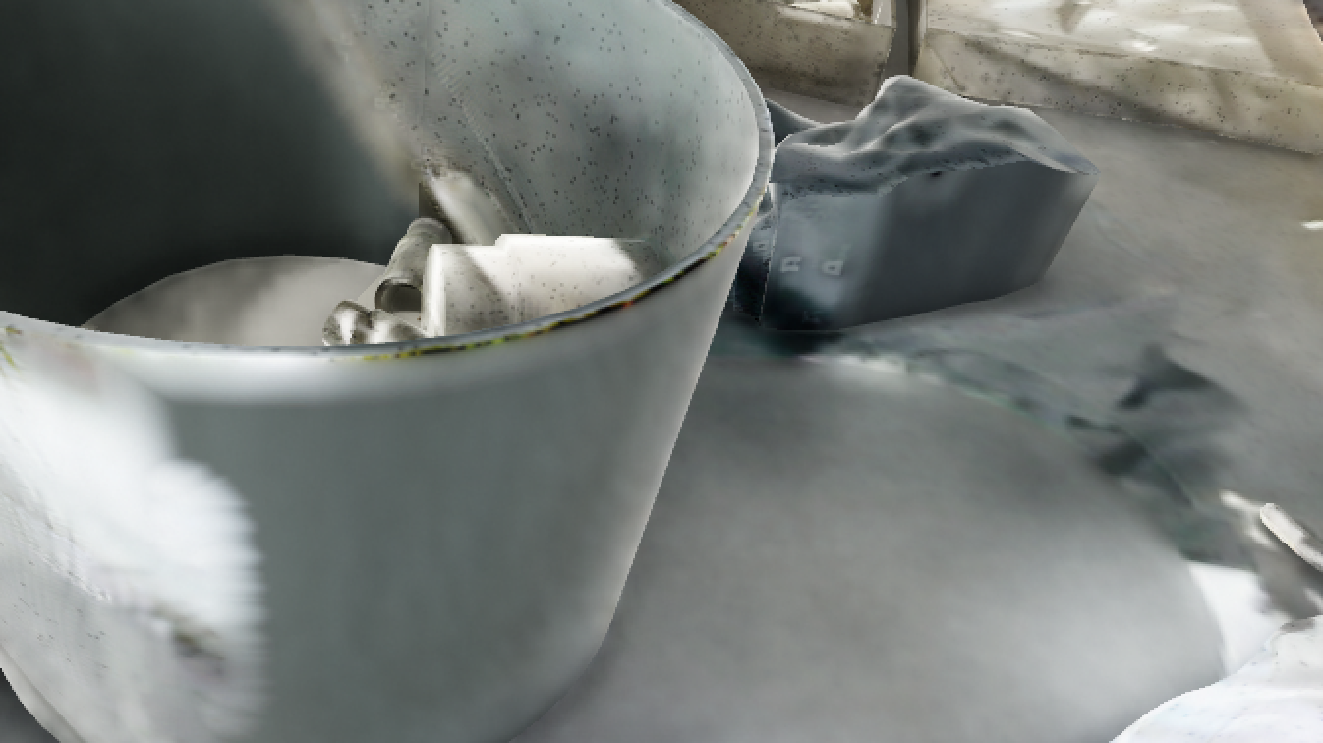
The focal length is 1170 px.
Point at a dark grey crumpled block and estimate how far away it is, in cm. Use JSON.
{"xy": [924, 215], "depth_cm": 38.7}
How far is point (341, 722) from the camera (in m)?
0.225
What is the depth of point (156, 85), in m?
0.276
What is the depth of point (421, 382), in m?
0.165
